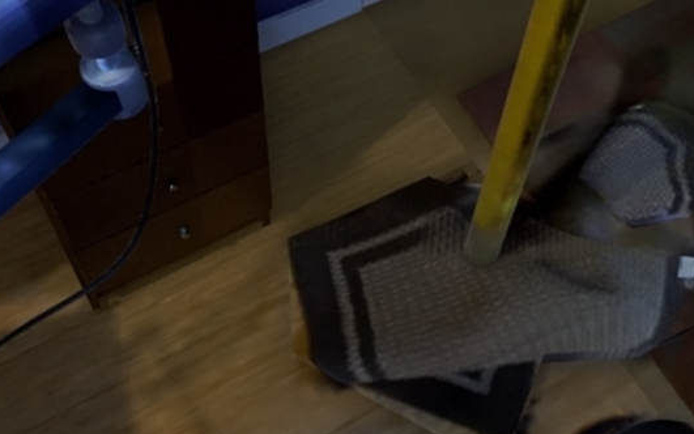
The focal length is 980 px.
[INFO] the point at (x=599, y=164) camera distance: 6.7 feet
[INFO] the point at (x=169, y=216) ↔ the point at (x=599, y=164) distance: 3.0 feet
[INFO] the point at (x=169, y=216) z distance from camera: 5.7 feet
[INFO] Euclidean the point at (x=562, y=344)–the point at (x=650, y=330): 0.6 feet
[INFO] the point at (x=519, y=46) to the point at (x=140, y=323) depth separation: 1.1 feet
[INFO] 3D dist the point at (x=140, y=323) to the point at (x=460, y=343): 2.0 feet
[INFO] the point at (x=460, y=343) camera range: 6.0 feet
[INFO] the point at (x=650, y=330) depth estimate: 6.1 feet
